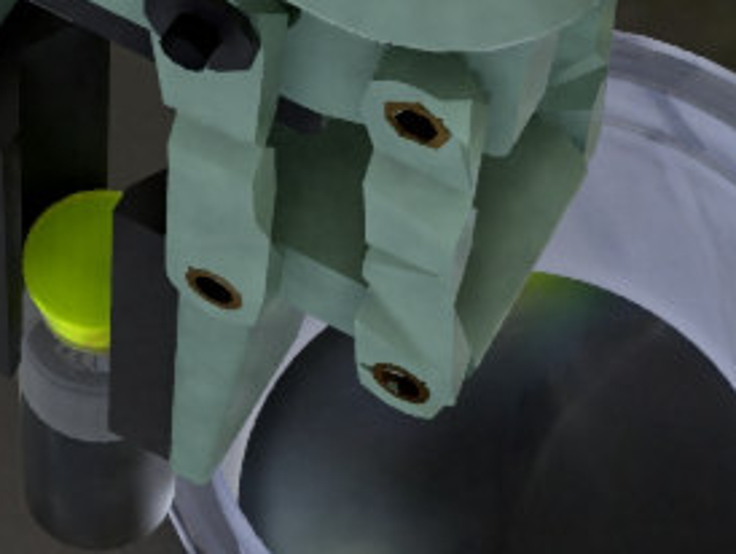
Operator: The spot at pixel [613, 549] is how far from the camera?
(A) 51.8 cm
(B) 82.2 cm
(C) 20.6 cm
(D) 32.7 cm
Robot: A
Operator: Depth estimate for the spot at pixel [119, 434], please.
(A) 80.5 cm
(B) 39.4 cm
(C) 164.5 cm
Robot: B
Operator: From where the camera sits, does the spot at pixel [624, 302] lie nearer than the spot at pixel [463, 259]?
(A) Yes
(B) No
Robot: B
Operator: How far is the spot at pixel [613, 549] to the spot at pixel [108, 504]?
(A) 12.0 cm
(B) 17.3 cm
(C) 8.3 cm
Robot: A
